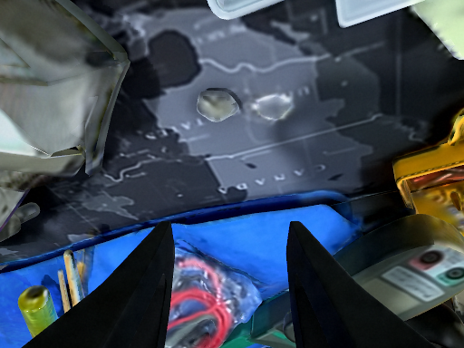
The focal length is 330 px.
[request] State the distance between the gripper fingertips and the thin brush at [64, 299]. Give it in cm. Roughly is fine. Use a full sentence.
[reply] The gap between the jaw tips and the thin brush at [64, 299] is about 19 centimetres.
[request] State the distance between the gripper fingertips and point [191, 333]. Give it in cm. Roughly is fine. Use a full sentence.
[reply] The gap between the jaw tips and point [191, 333] is about 17 centimetres.
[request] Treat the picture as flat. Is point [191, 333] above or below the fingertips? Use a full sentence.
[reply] Point [191, 333] appears below the fingertips in the picture.
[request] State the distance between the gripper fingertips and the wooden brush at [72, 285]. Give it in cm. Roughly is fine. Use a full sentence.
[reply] The gap between the jaw tips and the wooden brush at [72, 285] is about 16 centimetres.
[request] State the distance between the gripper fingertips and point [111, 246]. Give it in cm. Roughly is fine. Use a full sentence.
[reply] The gap between the jaw tips and point [111, 246] is about 14 centimetres.
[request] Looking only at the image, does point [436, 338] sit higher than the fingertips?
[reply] No.
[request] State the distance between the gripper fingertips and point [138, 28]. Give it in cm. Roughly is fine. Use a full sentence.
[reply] The gap between the jaw tips and point [138, 28] is about 9 centimetres.
